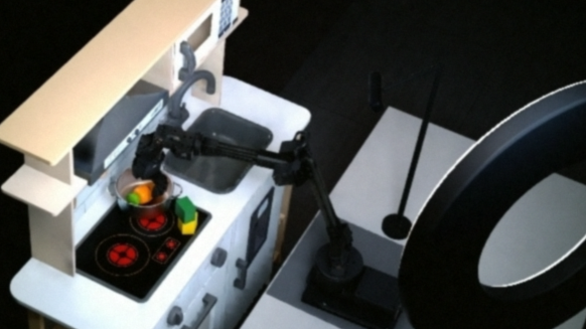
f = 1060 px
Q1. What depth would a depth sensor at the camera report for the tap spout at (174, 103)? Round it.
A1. 2.3m

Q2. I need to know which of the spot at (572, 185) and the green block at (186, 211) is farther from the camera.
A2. the spot at (572, 185)

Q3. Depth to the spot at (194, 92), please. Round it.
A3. 2.5m

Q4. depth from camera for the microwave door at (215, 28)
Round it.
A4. 2.2m

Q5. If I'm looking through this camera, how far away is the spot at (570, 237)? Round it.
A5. 2.5m

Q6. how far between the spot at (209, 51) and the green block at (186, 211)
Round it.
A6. 0.3m

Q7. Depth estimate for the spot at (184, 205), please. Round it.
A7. 2.1m

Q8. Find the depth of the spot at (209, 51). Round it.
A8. 2.2m

